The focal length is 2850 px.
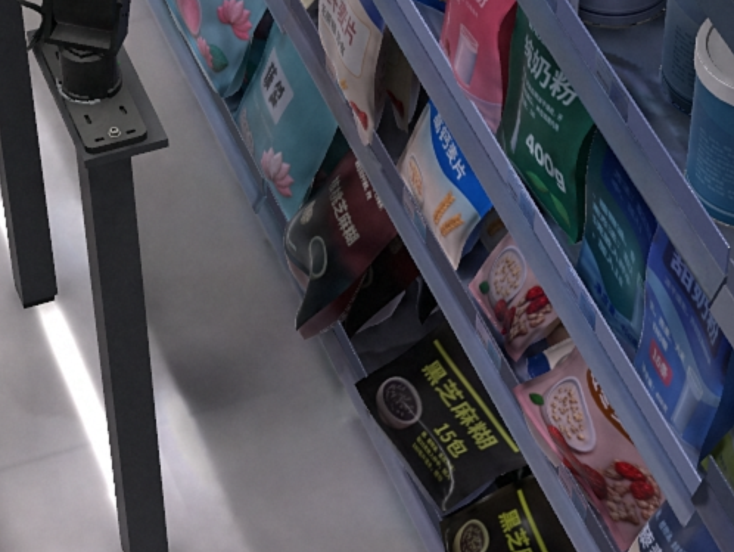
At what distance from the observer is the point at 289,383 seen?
3.94 metres

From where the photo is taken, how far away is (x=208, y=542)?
12.313 ft

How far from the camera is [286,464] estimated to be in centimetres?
384.3

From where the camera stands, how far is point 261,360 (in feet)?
13.03

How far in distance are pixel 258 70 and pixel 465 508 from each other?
79.5 centimetres

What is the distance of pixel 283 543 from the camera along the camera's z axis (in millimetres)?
3750

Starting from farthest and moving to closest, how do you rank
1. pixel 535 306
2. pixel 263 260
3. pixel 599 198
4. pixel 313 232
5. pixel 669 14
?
pixel 263 260 → pixel 313 232 → pixel 535 306 → pixel 599 198 → pixel 669 14

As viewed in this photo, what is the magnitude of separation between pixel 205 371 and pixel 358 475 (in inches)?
11.19

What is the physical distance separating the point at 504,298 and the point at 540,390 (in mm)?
162

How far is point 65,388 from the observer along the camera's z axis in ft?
12.92

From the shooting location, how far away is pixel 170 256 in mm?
4112

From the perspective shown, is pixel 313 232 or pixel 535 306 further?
pixel 313 232

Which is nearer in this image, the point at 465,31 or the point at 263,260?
the point at 465,31

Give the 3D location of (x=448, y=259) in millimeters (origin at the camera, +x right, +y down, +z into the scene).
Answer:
(99, -20, 3441)

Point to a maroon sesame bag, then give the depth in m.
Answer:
[338, 253], 3.759 m

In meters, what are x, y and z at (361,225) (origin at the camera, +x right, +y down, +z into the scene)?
(-0.007, -0.067, 3.753)

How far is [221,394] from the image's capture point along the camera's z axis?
3.93 meters

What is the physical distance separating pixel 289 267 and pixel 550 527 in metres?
0.62
